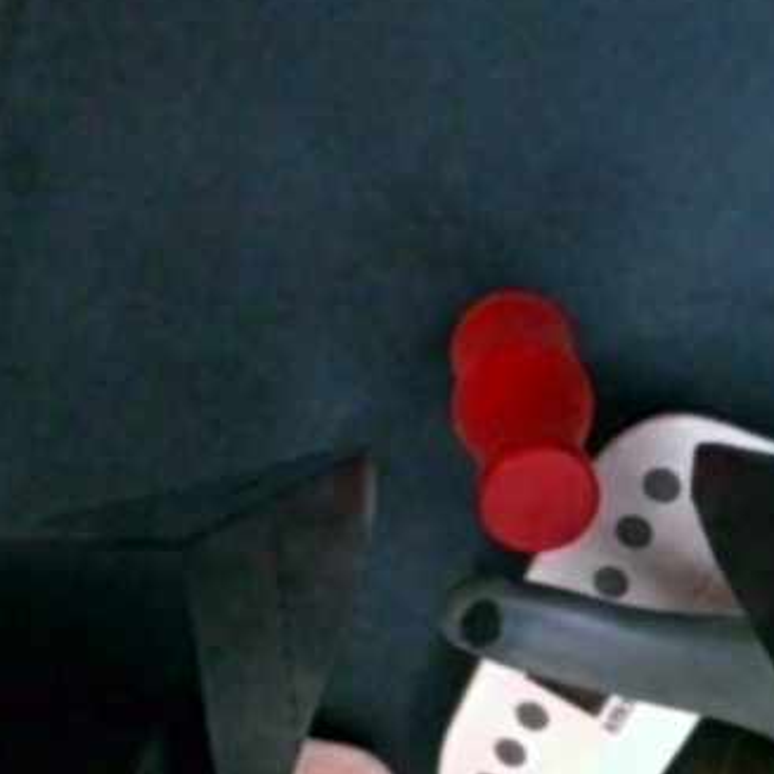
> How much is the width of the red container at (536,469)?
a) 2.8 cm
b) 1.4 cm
a
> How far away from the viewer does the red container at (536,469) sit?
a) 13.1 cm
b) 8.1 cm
a
